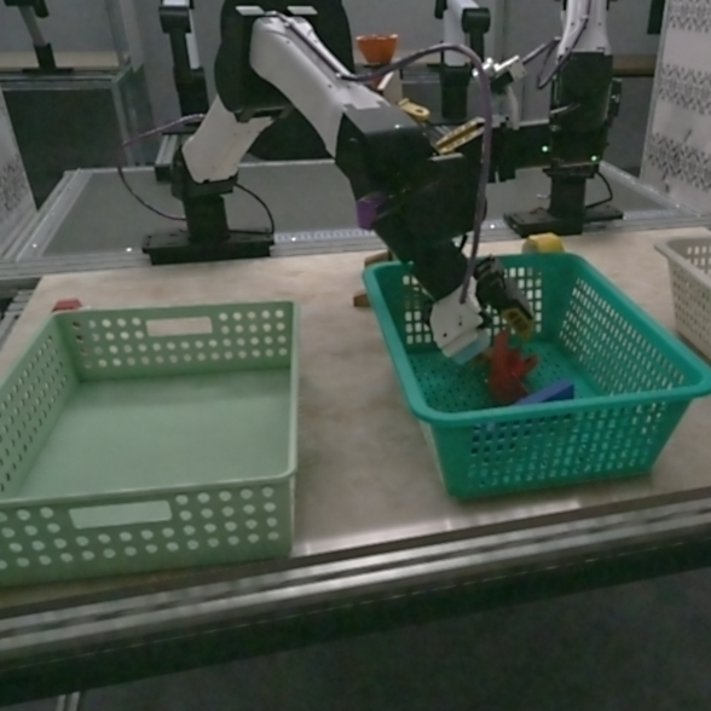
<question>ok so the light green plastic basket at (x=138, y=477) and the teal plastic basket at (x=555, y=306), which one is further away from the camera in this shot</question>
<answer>the teal plastic basket</answer>
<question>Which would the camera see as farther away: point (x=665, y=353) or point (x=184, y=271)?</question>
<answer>point (x=184, y=271)</answer>
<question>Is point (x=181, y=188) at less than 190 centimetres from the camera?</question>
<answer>yep</answer>
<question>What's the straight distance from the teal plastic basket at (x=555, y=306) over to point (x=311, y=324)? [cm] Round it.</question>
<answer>31 centimetres</answer>
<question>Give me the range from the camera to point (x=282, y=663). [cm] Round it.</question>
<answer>141 centimetres</answer>
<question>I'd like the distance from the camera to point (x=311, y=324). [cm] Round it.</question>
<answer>95 centimetres</answer>
